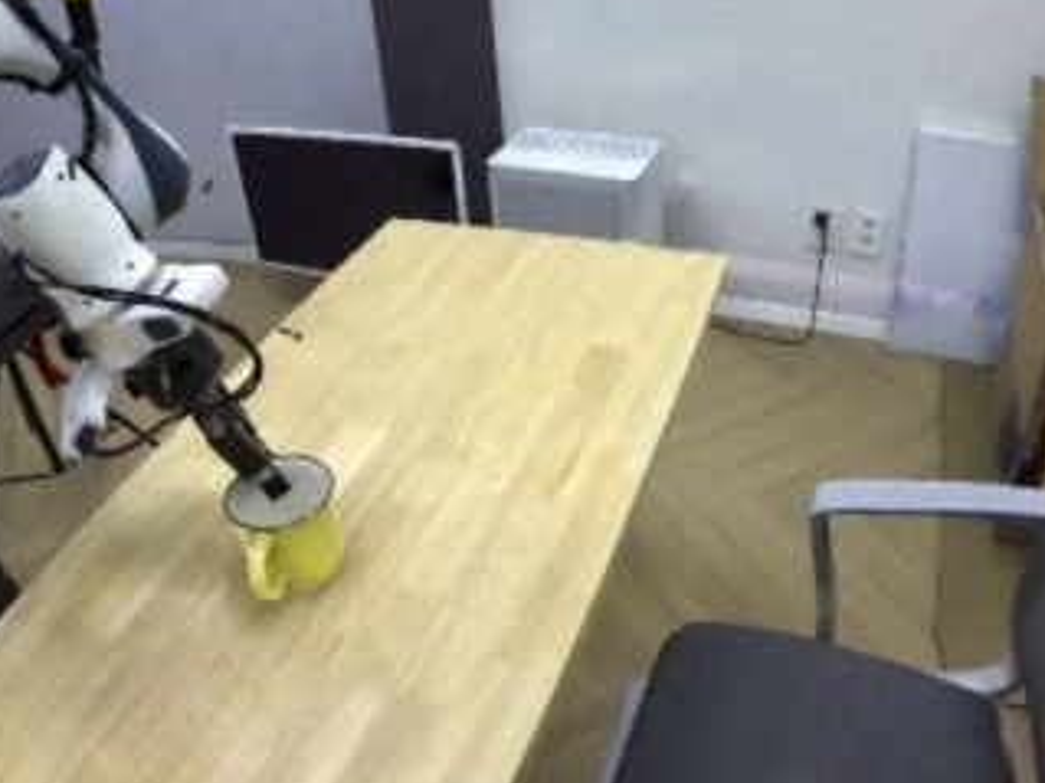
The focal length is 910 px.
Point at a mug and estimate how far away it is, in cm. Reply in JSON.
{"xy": [303, 555], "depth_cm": 75.3}
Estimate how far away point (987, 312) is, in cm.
194.3
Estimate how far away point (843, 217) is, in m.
2.012
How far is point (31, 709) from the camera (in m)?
0.703
